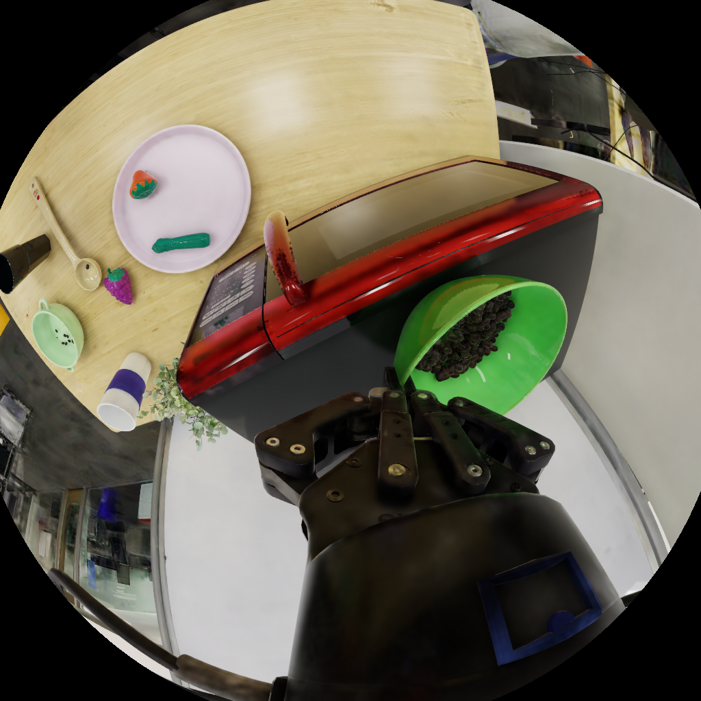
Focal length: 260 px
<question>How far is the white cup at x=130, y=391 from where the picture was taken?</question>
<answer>Somewhere near 37.1 cm.</answer>
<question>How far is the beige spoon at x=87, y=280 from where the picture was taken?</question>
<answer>Somewhere near 30.5 cm.</answer>
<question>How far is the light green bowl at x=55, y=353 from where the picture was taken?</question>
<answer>Somewhere near 32.9 cm.</answer>
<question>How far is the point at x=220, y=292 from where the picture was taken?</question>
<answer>Somewhere near 28.0 cm.</answer>
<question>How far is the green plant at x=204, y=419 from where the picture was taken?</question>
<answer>Somewhere near 34.8 cm.</answer>
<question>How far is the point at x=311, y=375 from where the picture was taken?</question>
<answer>Somewhere near 21.8 cm.</answer>
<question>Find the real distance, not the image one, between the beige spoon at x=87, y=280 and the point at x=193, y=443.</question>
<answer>Just about 48.0 cm.</answer>
